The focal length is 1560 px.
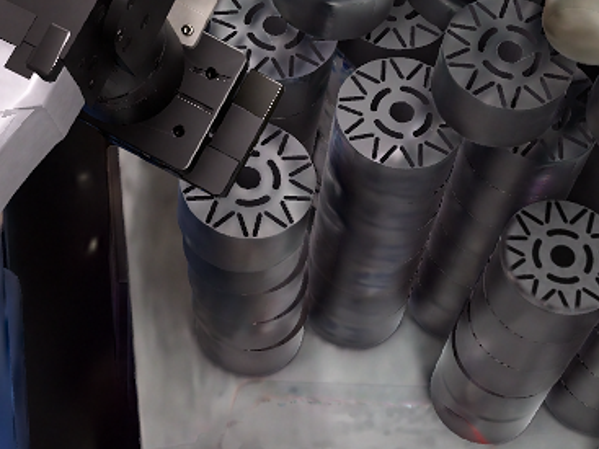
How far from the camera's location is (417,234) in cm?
94.3

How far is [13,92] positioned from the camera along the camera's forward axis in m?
0.540

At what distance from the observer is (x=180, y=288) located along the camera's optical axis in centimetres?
108.4

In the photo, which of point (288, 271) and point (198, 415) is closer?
point (288, 271)

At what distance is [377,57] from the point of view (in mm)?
907

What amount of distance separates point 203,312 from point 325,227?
10.5cm

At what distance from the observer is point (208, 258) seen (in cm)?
86.3

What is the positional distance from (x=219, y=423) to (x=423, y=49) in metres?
0.300

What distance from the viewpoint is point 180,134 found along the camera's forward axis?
0.728 meters

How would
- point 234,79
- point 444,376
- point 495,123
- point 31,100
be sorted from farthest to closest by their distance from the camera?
point 444,376 → point 495,123 → point 234,79 → point 31,100

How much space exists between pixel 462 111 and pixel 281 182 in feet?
0.353

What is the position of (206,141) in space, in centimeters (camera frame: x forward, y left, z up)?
(73.3, 4.4, 3.9)

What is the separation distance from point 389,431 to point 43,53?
22.41 inches

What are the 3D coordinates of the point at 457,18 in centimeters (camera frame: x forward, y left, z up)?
(86.3, -8.8, 11.4)

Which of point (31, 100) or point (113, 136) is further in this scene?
point (113, 136)

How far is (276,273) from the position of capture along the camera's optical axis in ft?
3.078

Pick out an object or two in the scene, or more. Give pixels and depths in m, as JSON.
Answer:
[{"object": "stacked core", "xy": [372, 248], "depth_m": 0.947}]

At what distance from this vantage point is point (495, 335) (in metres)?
0.931
